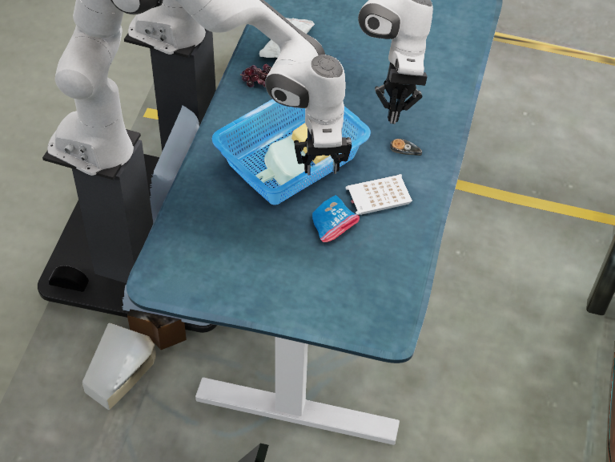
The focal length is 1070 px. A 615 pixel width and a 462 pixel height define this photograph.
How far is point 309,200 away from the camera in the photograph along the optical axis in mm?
2732

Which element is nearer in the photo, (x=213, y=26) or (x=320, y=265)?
(x=213, y=26)

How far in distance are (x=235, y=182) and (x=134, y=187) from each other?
31.1 centimetres

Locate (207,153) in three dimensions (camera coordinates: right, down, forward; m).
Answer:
(-0.265, -0.205, 2.826)

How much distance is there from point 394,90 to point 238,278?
0.638 m

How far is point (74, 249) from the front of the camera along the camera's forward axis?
3.423 m

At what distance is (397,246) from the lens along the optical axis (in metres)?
2.643

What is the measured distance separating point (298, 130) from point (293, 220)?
0.274 m

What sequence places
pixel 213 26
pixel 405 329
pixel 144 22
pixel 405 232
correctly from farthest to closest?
1. pixel 144 22
2. pixel 405 232
3. pixel 405 329
4. pixel 213 26

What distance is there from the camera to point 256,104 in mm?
2947

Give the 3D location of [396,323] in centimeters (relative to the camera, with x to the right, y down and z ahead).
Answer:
(20.9, 21.7, 249.8)

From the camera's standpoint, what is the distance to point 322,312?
2.513 metres

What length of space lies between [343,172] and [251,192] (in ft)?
0.816

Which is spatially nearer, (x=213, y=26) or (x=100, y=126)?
(x=213, y=26)

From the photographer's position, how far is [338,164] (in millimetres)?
2572

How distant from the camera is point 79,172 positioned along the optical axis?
2.811 meters

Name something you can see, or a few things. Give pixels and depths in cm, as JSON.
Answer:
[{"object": "dark red grapes", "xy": [255, 73], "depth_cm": 297.9}, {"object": "white printed packet", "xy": [375, 194], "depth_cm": 272.8}, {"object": "blue basket", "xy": [295, 185], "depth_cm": 267.9}]

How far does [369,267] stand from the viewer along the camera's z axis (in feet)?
8.531
